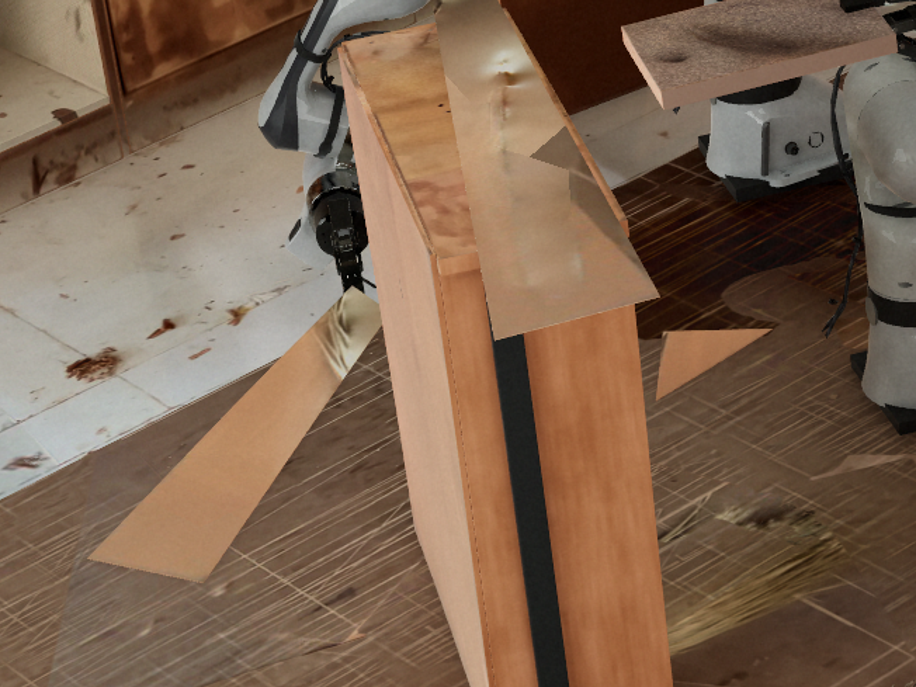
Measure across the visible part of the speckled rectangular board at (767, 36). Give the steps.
Actual size ≈ 22.9 cm
Edges: (639, 69), (877, 9)
Size in the image = √((877 - 639)² + (69 - 9)²) = 245 px
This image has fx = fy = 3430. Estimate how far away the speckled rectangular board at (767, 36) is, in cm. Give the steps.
Distance = focal length · actual size / size in the image = 3430 · 22.9 / 245 = 320.6 cm
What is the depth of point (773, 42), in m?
3.181
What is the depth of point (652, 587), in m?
3.395
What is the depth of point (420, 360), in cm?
345.2
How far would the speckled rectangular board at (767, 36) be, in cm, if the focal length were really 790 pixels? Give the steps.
Distance = focal length · actual size / size in the image = 790 · 22.9 / 245 = 73.8 cm
